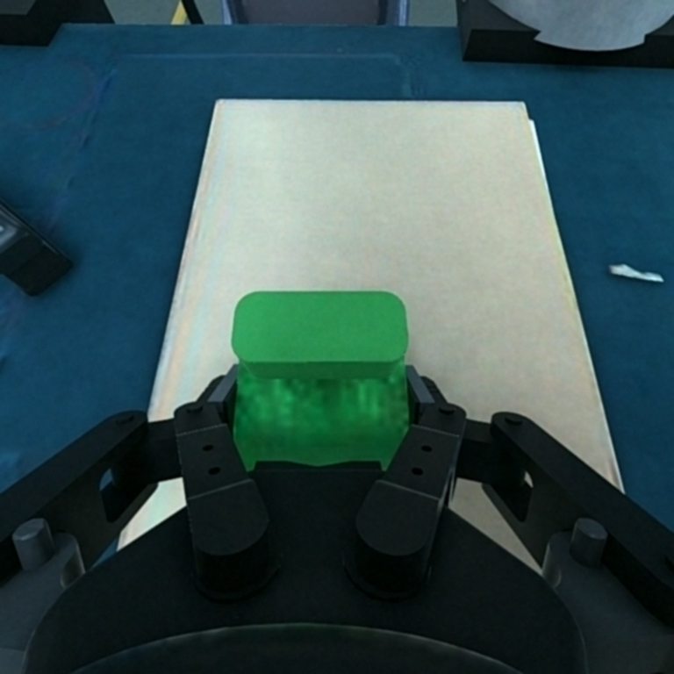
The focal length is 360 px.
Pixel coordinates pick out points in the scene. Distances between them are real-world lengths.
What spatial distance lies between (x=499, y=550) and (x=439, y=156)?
0.746ft

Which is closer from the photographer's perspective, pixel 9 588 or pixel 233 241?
pixel 9 588

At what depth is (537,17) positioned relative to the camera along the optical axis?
0.250 m

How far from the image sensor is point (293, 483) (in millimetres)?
80

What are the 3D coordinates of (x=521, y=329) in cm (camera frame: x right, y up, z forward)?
(9.5, 0.4, 18.2)

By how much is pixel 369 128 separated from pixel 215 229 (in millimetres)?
124

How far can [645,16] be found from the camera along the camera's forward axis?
0.788 feet

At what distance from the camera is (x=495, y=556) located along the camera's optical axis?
0.205 feet

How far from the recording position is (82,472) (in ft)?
0.265

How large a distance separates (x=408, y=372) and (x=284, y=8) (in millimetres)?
494

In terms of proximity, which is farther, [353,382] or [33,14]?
[33,14]

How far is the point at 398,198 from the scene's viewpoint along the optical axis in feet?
0.705

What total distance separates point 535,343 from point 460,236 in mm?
72

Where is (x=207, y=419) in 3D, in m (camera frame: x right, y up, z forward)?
(-0.038, -0.024, 0.104)

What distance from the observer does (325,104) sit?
9.70 inches

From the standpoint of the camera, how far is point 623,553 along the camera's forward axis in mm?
64

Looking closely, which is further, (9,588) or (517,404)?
(517,404)

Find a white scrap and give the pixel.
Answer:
(622, 270)
